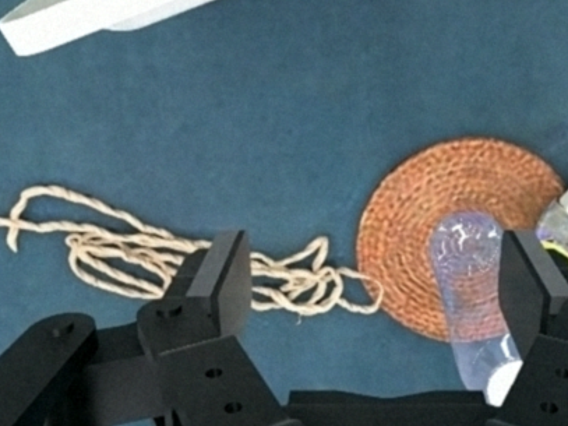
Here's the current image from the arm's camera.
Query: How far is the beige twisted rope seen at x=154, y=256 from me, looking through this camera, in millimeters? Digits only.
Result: 489
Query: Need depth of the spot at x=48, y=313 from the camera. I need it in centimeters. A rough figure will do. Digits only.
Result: 52
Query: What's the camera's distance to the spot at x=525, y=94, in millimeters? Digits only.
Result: 420
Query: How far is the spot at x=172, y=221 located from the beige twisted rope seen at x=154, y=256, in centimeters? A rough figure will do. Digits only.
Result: 3
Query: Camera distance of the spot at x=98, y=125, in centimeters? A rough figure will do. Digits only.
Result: 46
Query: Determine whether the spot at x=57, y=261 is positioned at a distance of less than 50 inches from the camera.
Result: Yes.
